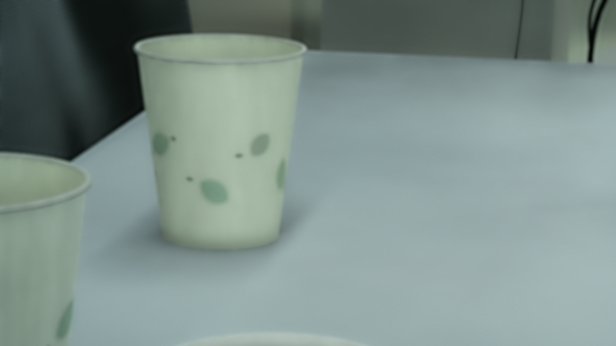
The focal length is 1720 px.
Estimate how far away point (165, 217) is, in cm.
74.6
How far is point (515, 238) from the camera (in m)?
0.767
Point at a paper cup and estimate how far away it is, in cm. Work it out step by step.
Position in the image: (205, 101)
Endpoints: (150, 141), (290, 141)
Apparent size = 290 - 150 = 140 px
Real size ≈ 6.0 cm
Depth = focal length × real size / apparent size = 1720 × 6.0 / 140 = 73.7 cm
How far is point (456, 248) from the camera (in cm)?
74.8
